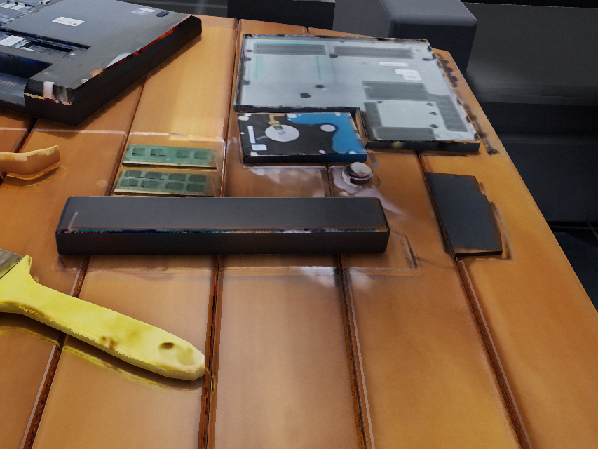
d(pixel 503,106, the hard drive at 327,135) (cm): 117.7
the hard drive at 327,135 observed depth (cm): 53.3
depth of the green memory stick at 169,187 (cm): 46.7
